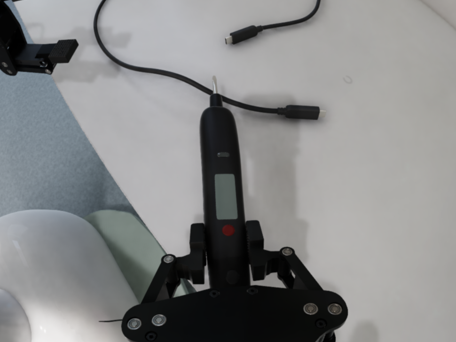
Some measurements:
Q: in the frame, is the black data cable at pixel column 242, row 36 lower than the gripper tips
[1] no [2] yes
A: 1
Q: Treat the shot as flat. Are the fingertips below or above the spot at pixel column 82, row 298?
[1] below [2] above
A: 2
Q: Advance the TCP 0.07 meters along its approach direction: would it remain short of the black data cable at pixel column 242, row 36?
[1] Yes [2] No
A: 1
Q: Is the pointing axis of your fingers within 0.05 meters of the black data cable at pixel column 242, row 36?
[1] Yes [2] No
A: 2
